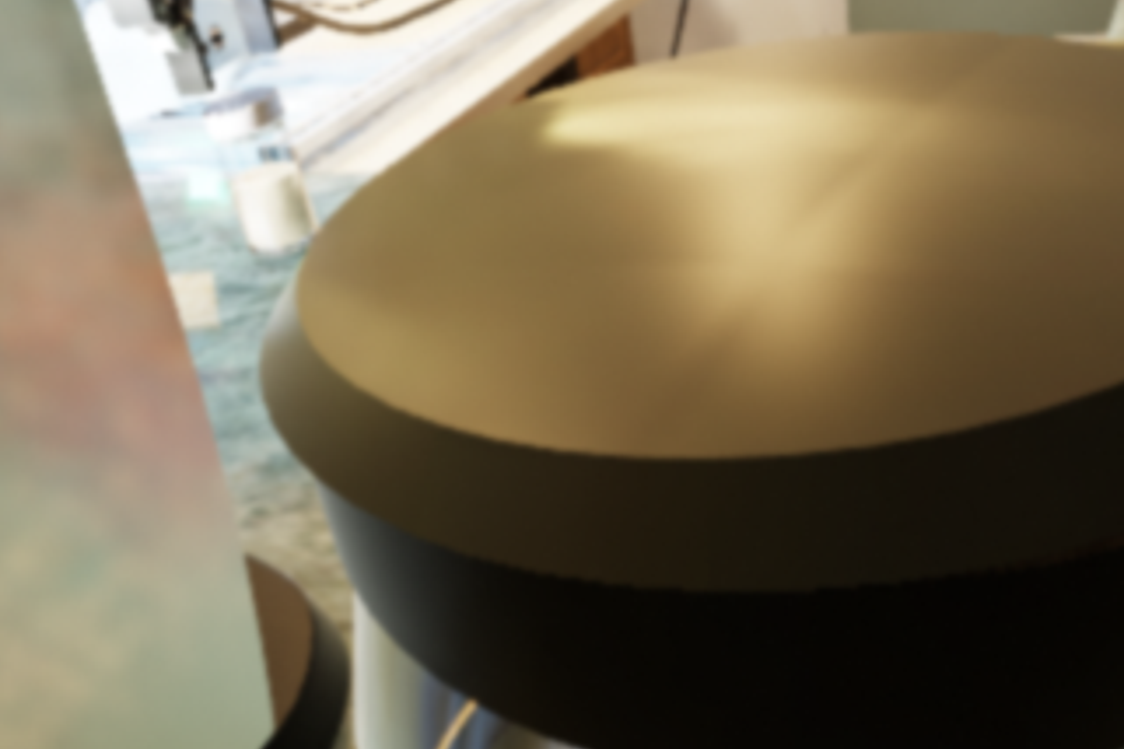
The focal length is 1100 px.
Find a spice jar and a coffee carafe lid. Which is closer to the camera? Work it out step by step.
Spice jar: pixel (292, 215), depth ≈ 64.4 cm
Coffee carafe lid: pixel (660, 418), depth ≈ 9.4 cm
Depths: 9.4 < 64.4
Closer: coffee carafe lid
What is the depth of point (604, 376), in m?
0.102
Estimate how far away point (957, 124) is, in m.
0.131
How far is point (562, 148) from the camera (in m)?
0.155
